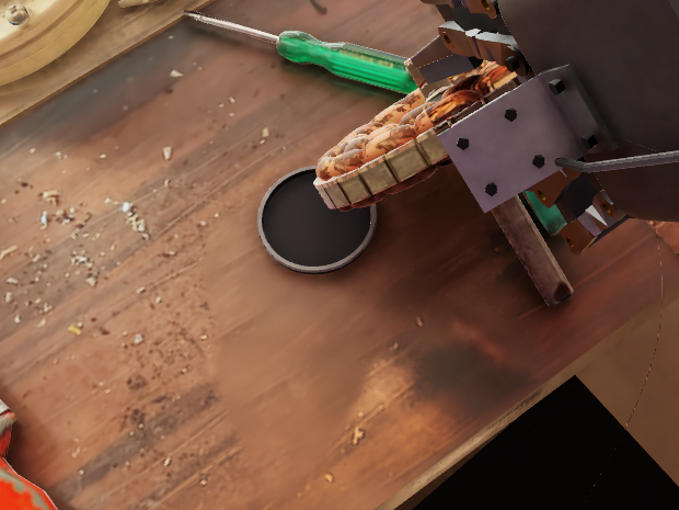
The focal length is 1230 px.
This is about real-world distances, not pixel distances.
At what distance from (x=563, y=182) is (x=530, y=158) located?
0.051m

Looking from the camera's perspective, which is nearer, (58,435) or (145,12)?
(58,435)

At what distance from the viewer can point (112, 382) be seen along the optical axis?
0.550 meters

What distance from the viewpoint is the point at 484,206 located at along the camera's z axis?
0.366 m

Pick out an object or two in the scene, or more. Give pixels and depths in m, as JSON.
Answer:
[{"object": "green screwdriver", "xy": [306, 47], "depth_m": 0.604}]

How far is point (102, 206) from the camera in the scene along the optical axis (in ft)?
1.936

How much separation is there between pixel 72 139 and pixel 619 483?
0.608 meters

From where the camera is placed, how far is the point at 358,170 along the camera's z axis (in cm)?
48.1

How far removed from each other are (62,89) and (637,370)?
861mm

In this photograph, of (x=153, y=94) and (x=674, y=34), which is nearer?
(x=674, y=34)

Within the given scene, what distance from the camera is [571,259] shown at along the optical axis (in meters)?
0.553

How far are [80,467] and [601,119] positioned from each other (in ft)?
0.972

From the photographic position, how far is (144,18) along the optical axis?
24.94 inches

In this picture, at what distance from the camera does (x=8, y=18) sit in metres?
0.578

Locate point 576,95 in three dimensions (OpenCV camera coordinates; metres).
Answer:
(0.066, -0.044, 0.342)

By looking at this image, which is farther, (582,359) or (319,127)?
(319,127)

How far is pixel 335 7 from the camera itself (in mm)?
628

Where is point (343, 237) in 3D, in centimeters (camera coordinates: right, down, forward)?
(0.2, -0.8, 56.7)
